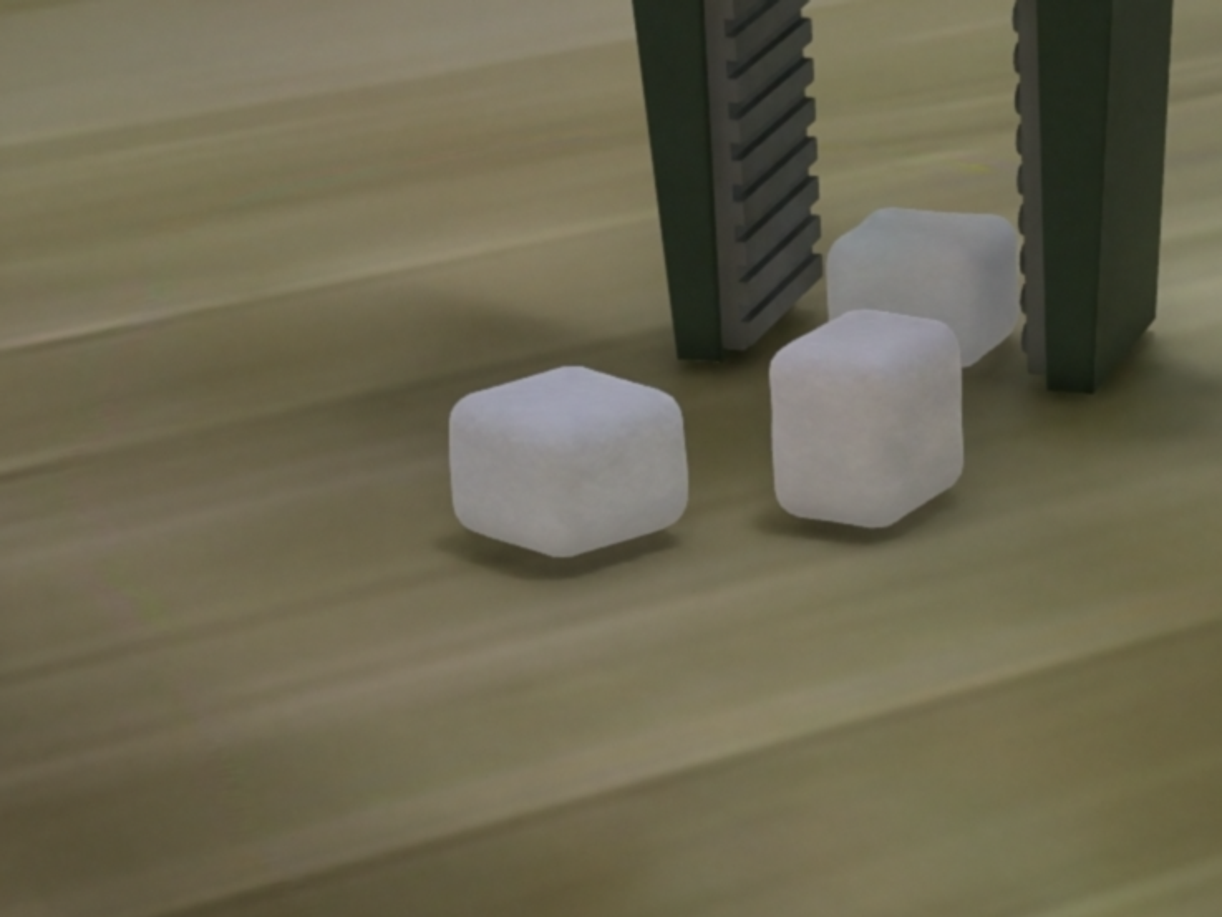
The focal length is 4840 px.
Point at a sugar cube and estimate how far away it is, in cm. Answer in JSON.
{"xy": [833, 398], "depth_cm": 42.7}
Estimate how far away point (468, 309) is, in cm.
50.5
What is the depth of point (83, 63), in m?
0.62
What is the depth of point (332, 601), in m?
0.42
